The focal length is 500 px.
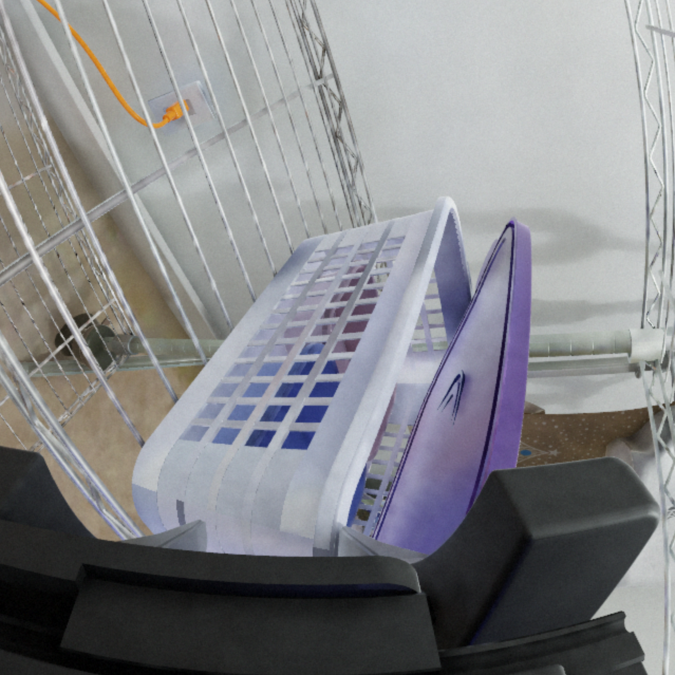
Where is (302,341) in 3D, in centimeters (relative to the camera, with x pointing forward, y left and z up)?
(24.2, 1.7, -0.2)

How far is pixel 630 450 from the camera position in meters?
0.44

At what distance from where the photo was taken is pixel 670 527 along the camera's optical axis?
0.47 m

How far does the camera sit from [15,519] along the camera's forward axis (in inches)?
1.64

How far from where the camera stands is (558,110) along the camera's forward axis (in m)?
0.63

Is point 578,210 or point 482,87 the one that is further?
point 578,210

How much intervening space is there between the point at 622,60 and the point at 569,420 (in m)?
0.49

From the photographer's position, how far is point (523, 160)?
27.79 inches

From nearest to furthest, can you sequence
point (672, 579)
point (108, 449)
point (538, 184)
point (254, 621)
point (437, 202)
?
1. point (254, 621)
2. point (437, 202)
3. point (672, 579)
4. point (538, 184)
5. point (108, 449)

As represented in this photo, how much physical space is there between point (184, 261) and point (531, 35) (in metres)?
0.85

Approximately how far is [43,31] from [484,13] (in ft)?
2.58

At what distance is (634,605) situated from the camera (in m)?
1.41

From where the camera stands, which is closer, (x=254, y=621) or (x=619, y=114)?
(x=254, y=621)

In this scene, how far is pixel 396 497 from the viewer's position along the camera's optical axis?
0.32 m

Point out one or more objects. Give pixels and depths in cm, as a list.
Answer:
- plastic basket [236,482]: 17.8 cm

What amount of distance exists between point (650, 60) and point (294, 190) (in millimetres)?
578

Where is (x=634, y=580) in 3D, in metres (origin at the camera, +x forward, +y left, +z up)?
(0.475, -0.354, -0.295)

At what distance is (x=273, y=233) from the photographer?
0.95m
